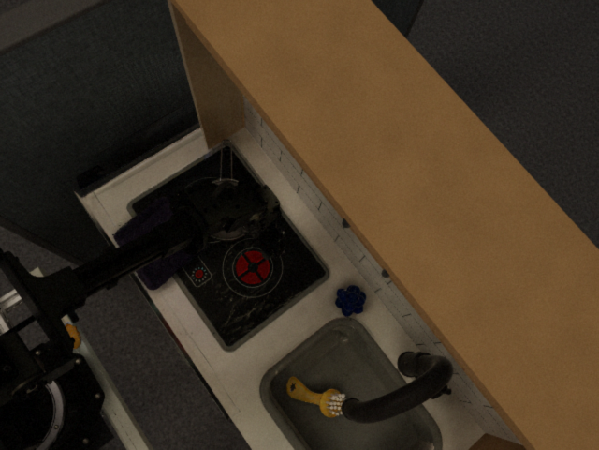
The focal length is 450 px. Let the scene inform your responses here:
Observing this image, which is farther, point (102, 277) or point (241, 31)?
point (102, 277)

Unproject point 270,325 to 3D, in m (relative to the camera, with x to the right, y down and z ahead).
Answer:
(-0.044, 0.149, 0.669)

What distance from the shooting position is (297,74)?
0.963 ft

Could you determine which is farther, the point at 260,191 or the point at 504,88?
the point at 504,88

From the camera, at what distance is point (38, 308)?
1.051 ft

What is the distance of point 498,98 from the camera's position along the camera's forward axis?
1578 millimetres

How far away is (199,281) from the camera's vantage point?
2.212 feet

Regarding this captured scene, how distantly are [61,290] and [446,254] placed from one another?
27.4 cm

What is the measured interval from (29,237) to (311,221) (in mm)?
543

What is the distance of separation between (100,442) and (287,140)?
536 millimetres

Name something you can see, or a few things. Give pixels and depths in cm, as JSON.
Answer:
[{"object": "yellow brush", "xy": [334, 402], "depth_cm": 68.1}, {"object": "blue grapes", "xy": [352, 299], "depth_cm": 65.3}]

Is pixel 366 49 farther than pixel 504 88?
No

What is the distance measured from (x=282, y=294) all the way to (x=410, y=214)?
0.432 m

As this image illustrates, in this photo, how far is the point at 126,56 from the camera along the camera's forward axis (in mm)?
631

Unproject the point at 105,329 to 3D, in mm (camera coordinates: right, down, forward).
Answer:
(-540, 290, 1254)

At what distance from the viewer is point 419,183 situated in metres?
0.279

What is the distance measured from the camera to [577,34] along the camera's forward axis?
1689 mm

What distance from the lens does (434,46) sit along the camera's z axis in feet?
5.312
